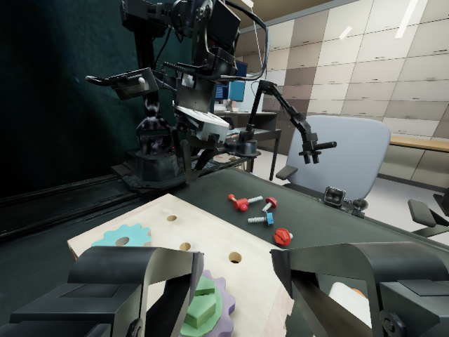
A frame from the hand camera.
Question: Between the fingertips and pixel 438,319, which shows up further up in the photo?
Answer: the fingertips

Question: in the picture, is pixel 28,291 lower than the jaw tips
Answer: yes

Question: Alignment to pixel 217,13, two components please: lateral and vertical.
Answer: 1.7 cm to the left / 25.4 cm up

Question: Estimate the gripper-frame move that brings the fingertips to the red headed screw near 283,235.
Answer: 11.0 cm to the right / 4.8 cm down / 21.8 cm forward

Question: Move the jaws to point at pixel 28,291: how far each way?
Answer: 29.4 cm to the left / 10.3 cm down

